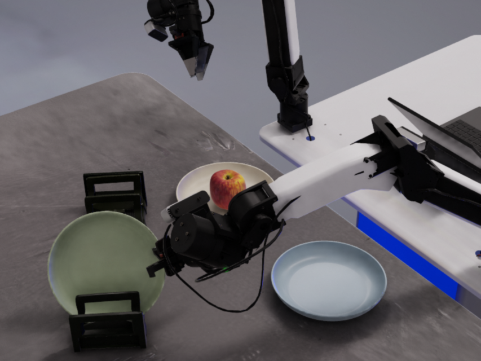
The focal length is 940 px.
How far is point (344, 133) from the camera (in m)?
2.03
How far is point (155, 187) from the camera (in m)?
1.89
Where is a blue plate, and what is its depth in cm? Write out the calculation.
Location: (299, 277)
Endpoints: (271, 280), (386, 280)
Size in pixels = 386 - 271 = 115 px
True size ~ 19.8 cm
Distance = focal length * true size / size in pixels = 940 * 19.8 / 115 = 161.8 cm
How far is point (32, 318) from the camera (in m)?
1.60
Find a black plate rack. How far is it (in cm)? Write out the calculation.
Location: (124, 331)
Endpoints: (69, 323), (144, 319)
Size in pixels = sqrt((144 - 69)**2 + (323 - 319)**2) = 75 px
True size ~ 12.0 cm
Distance = focal length * true size / size in pixels = 940 * 12.0 / 75 = 150.4 cm
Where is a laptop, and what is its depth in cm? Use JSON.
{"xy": [454, 142], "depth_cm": 178.7}
